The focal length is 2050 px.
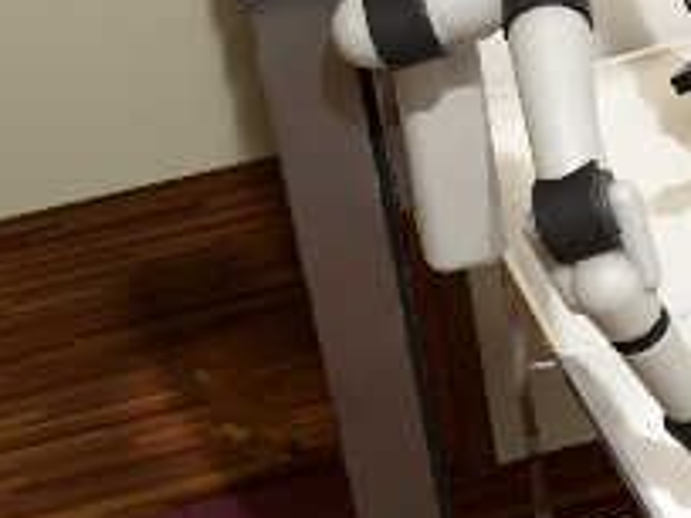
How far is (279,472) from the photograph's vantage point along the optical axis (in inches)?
134.34

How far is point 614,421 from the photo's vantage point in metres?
2.273

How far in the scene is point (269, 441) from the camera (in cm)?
348.6

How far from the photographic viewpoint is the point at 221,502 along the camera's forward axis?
3.359 metres

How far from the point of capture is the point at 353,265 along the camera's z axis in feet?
7.511

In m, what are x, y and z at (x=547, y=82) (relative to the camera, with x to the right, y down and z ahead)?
(0.186, -0.163, 1.886)

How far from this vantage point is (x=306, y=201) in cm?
223.9

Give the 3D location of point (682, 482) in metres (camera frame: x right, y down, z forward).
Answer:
(0.358, 0.238, 2.162)

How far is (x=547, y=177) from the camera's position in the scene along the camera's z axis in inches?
73.53

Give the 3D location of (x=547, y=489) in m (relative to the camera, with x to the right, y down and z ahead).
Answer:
(0.322, 0.368, 3.259)

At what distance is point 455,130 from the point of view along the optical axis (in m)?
2.172

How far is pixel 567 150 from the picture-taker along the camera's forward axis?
6.107 feet
